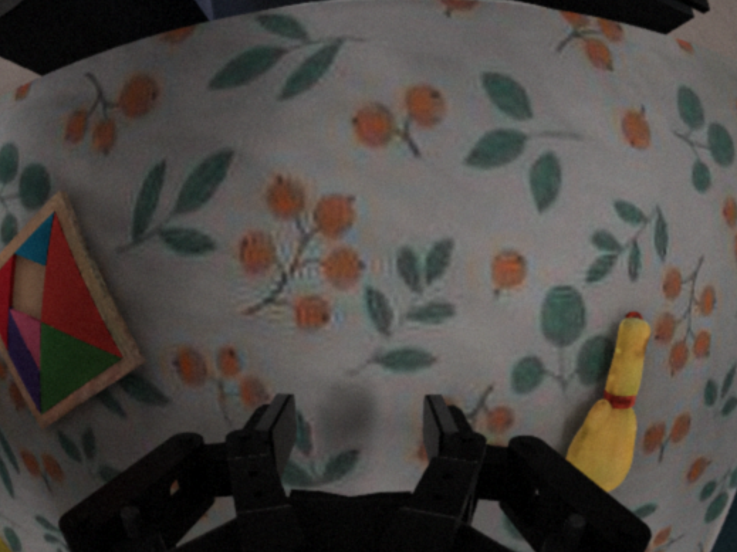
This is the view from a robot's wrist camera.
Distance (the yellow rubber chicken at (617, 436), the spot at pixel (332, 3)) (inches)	11.7
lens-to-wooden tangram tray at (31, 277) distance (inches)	7.8
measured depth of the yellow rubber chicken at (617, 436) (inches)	7.3
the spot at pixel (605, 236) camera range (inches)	8.0
